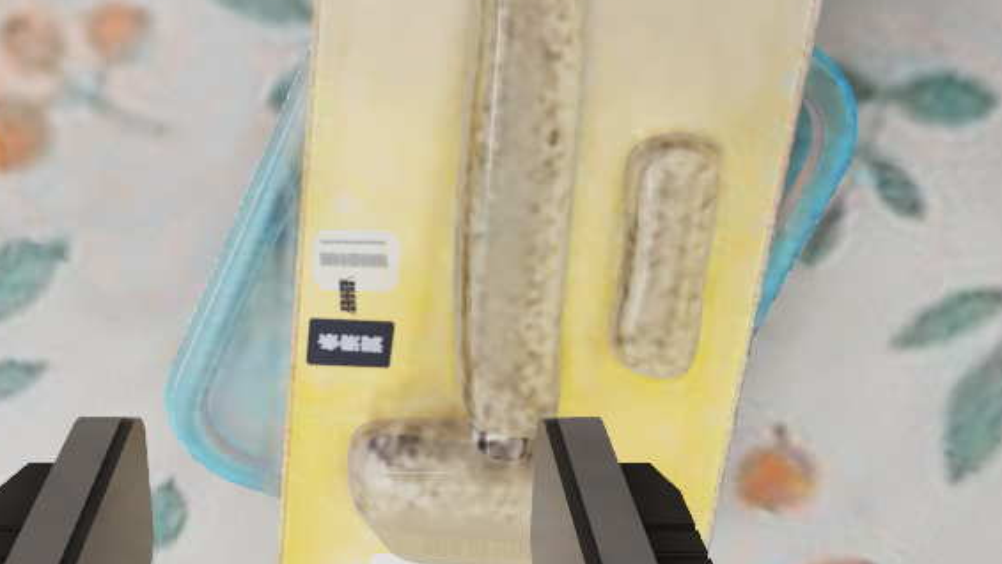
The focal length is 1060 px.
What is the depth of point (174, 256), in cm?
27.9
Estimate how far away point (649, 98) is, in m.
0.21
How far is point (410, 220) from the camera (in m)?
0.22
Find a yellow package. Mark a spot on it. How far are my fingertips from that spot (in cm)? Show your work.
Where the fingertips would meet: pixel (339, 507), depth ≈ 12.2 cm
Yellow package: pixel (579, 59), depth ≈ 19.7 cm
Forward = object depth − fingertip depth = 19.7 − 12.2 = 7.5 cm
Right of the fingertips ≈ 4.2 cm
Down from the fingertips ≈ -5.8 cm
Total distance = √(forward² + right² + down²) = √(7.5² + 4.2² + (-5.8)²) = 10.4 cm
